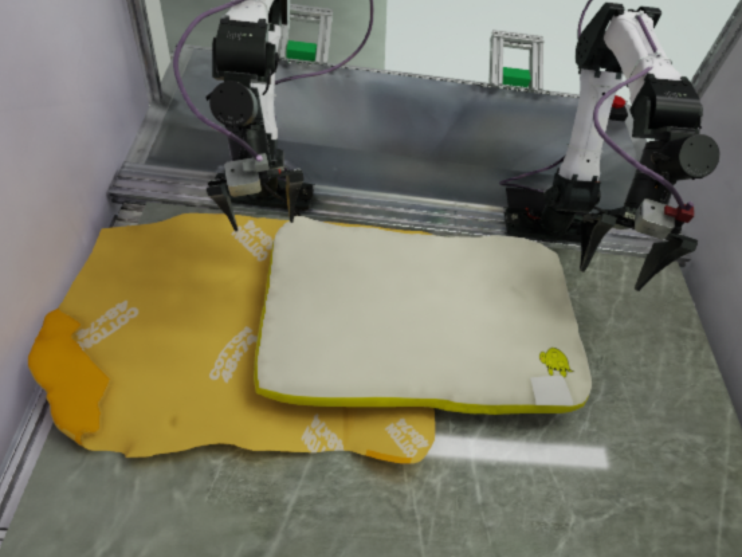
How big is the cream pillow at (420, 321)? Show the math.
Physical span ≈ 52.0 cm
Endpoints: (263, 307), (579, 337)
Span in the image = √((579 - 263)² + (337 - 307)²) = 317 px
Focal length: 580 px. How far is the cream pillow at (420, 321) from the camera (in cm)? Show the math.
Depth = focal length × physical span / span in the image = 580 × 52.0 / 317 = 95.1 cm
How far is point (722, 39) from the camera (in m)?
1.17
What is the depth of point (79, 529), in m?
0.78
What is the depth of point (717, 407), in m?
1.01
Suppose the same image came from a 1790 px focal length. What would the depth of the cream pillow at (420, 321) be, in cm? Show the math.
Depth = focal length × physical span / span in the image = 1790 × 52.0 / 317 = 293.6 cm
